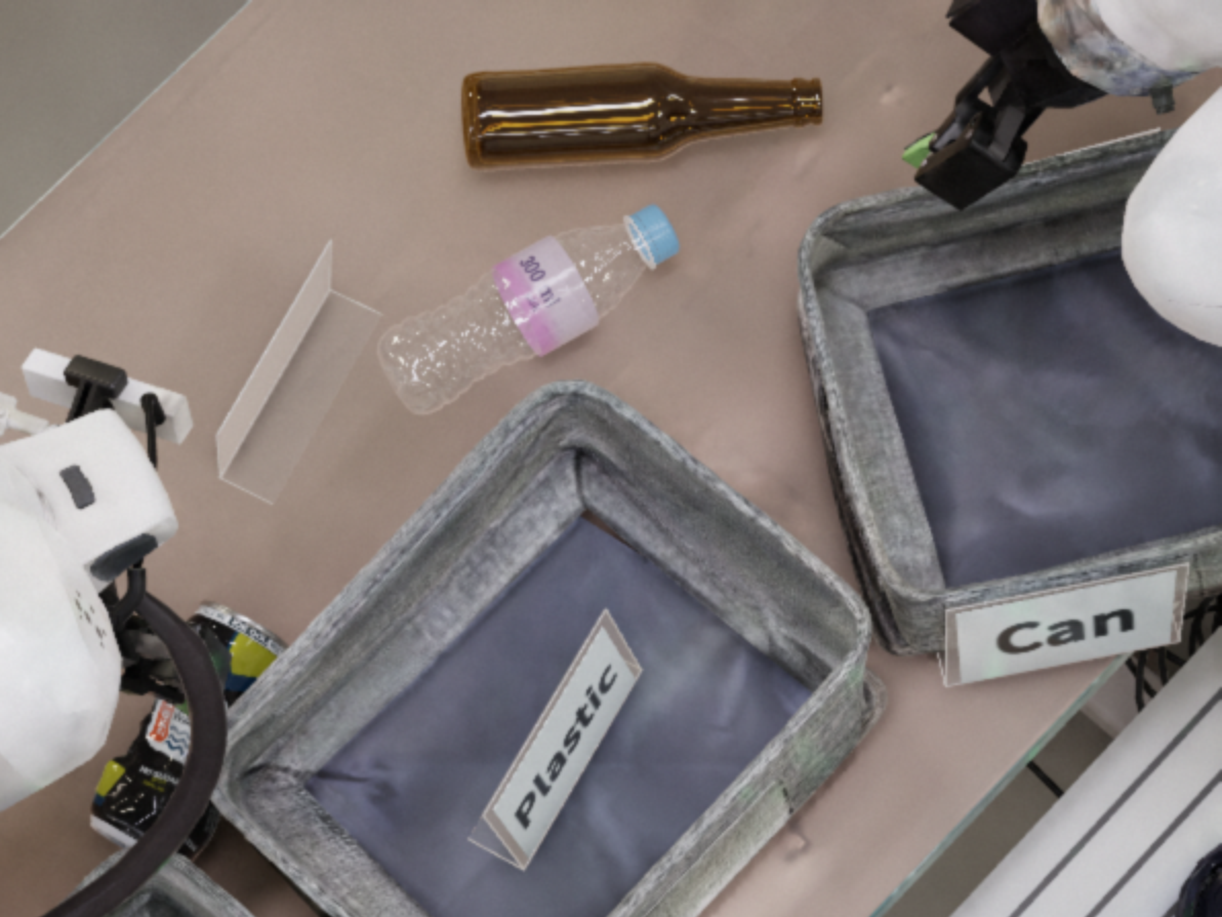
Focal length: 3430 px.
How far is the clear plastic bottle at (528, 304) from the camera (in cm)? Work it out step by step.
Actual size ≈ 15.5 cm
Opposite edges: (391, 383), (643, 239)
Apparent size = sqrt((643 - 391)^2 + (383 - 239)^2) = 290 px
Depth = focal length * actual size / apparent size = 3430 * 15.5 / 290 = 183.3 cm
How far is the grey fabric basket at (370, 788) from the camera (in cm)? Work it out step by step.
Actual size ≈ 24.0 cm
Opposite edges: (373, 556), (725, 886)
Apparent size = sqrt((725 - 373)^2 + (886 - 556)^2) = 482 px
Depth = focal length * actual size / apparent size = 3430 * 24.0 / 482 = 170.8 cm
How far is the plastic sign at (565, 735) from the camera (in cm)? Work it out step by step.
Actual size ≈ 12.9 cm
Opposite edges: (495, 855), (623, 638)
Apparent size = sqrt((623 - 495)^2 + (855 - 638)^2) = 252 px
Depth = focal length * actual size / apparent size = 3430 * 12.9 / 252 = 175.6 cm
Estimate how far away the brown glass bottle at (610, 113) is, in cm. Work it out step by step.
Actual size ≈ 19.3 cm
Opposite edges: (461, 122), (822, 102)
Apparent size = sqrt((822 - 461)^2 + (122 - 102)^2) = 362 px
Depth = focal length * actual size / apparent size = 3430 * 19.3 / 362 = 182.9 cm
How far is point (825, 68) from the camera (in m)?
1.878
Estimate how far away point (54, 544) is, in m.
1.391
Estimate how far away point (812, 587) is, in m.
1.693
